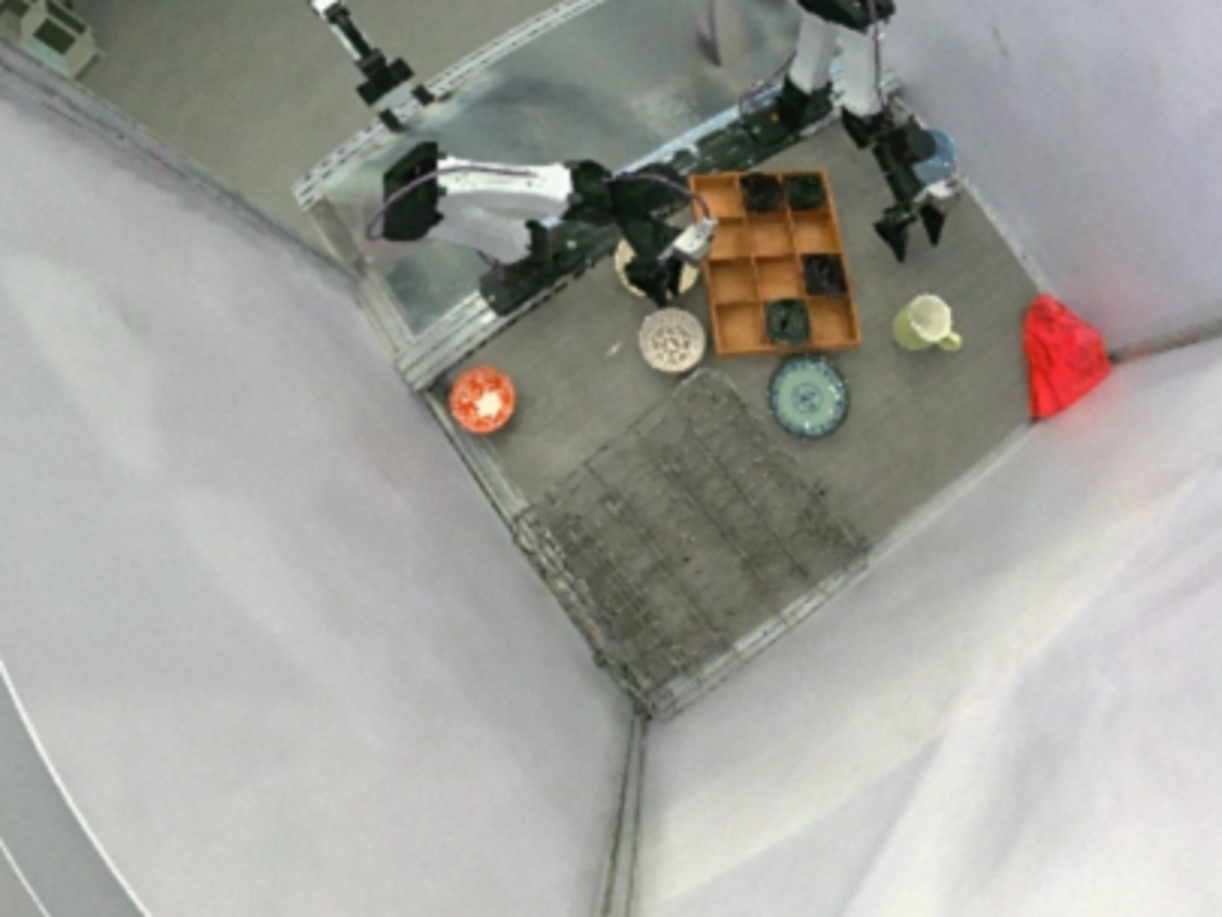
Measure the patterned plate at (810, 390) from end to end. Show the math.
Real size ≈ 15.4 cm
Endpoints: (778, 366), (840, 428)
Size in the image = sqrt((840 - 778)^2 + (428 - 366)^2) = 88 px
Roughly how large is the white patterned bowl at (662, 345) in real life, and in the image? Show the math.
Real size ≈ 11.6 cm
Endpoints: (642, 325), (702, 355)
Size in the image = sqrt((702 - 642)^2 + (355 - 325)^2) = 67 px
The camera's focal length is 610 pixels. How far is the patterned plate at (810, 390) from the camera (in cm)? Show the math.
Depth = focal length * real size / size in the image = 610 * 15.4 / 88 = 106.8 cm
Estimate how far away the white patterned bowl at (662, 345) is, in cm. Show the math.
Depth = focal length * real size / size in the image = 610 * 11.6 / 67 = 105.6 cm
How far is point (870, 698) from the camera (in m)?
0.625
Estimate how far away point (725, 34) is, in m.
1.022
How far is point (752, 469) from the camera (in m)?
1.052
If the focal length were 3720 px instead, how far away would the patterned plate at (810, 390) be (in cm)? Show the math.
Depth = focal length * real size / size in the image = 3720 * 15.4 / 88 = 651.0 cm
